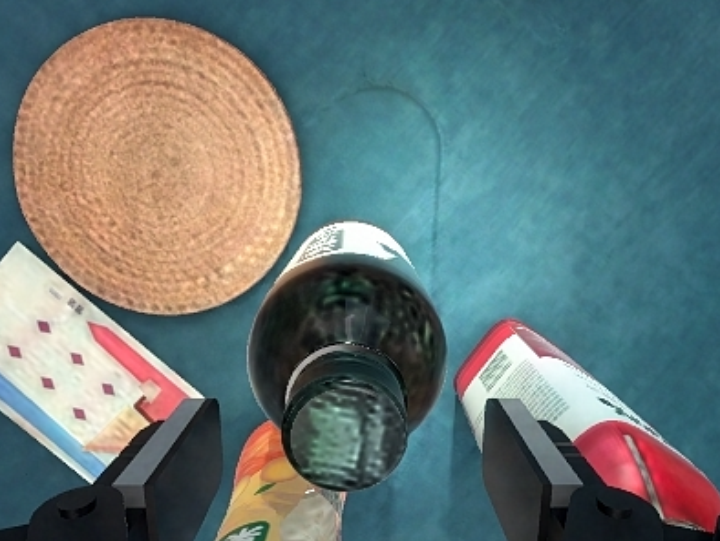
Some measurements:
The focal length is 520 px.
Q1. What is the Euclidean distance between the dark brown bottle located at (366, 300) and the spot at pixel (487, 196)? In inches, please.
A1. 6.9in

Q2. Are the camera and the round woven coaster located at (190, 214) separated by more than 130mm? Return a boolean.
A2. true

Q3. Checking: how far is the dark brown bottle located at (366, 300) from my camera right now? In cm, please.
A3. 14.5cm

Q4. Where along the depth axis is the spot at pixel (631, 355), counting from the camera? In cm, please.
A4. 31.5cm

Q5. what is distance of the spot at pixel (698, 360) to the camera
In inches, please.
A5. 12.5in

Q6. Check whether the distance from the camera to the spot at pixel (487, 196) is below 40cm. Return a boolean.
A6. true

